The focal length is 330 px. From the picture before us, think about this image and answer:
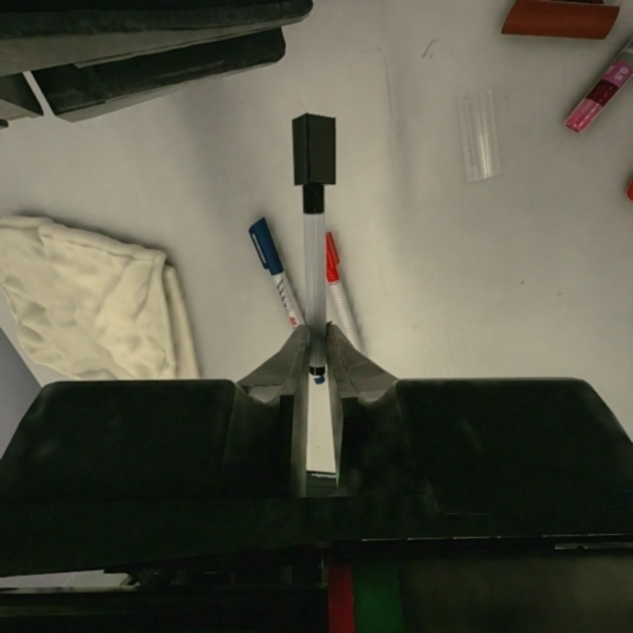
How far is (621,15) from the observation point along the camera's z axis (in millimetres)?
140

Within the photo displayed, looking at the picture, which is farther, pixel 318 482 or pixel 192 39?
pixel 318 482

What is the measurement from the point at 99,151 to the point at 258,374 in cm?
29.1

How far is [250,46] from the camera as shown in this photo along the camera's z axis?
0.110m

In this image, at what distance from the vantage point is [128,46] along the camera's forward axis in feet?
0.242

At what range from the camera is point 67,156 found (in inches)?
11.26

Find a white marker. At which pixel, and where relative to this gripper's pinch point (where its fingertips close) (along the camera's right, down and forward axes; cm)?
(316,305), offset (0.0, -0.7, -0.4)

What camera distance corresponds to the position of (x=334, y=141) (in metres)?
0.122

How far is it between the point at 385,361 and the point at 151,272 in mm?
211

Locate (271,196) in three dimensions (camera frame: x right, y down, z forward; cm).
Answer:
(-3.2, -8.6, 23.2)

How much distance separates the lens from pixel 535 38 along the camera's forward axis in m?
0.152

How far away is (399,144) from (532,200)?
0.263 ft

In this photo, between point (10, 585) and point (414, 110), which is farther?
point (10, 585)

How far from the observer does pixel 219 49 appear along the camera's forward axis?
10.7cm

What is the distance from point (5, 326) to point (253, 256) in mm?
441

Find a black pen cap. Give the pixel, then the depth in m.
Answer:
(322, 151), 0.120 m

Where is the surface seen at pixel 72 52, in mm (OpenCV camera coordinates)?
(-52, -56, 69)

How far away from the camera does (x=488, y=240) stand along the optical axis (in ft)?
0.638

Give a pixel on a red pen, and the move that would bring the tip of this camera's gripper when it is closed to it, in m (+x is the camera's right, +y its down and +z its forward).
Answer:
(592,108), offset (0.125, -0.096, 0.005)

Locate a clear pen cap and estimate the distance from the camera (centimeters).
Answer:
(479, 127), 16.4 centimeters

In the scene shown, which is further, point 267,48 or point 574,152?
point 574,152
